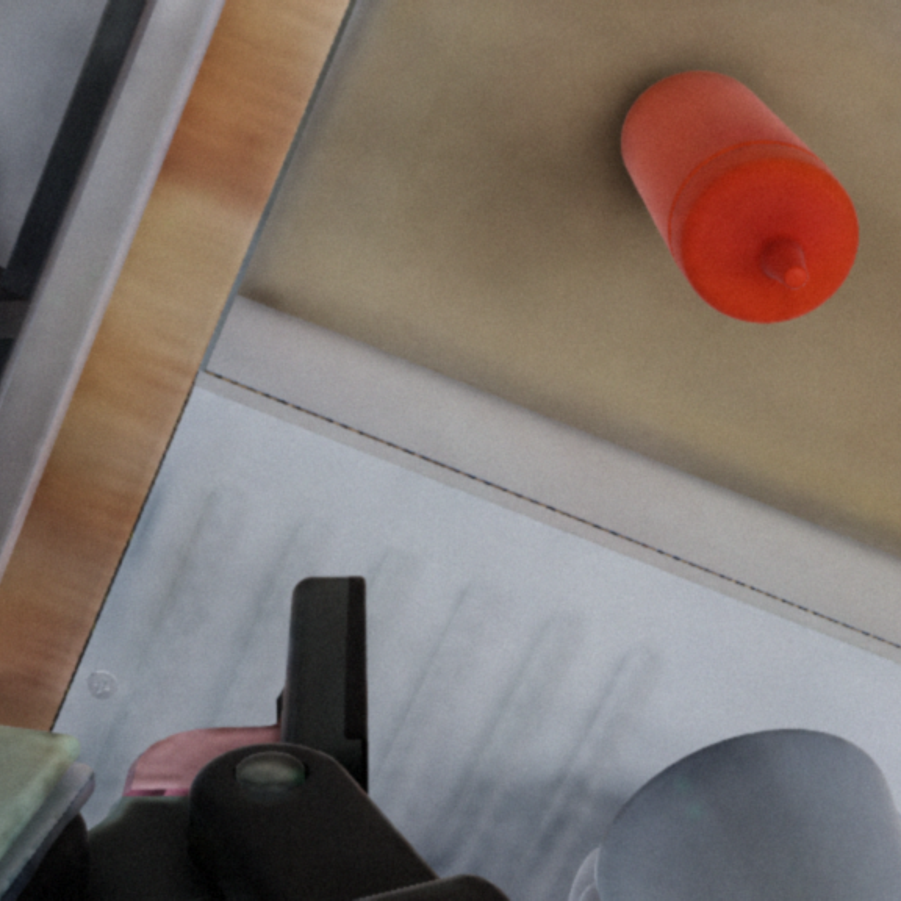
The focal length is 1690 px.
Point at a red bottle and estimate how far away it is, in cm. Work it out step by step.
Position in the image: (720, 138)
Endpoints: (666, 244), (807, 145)
Span in the image = sqrt((807 - 666)^2 + (244 - 145)^2) = 172 px
True span ≈ 3.2 cm
Depth = focal length * true span / span in the image = 1690 * 3.2 / 172 = 31.4 cm
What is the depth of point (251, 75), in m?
0.311
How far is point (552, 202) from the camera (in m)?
0.406
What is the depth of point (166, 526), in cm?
33.8
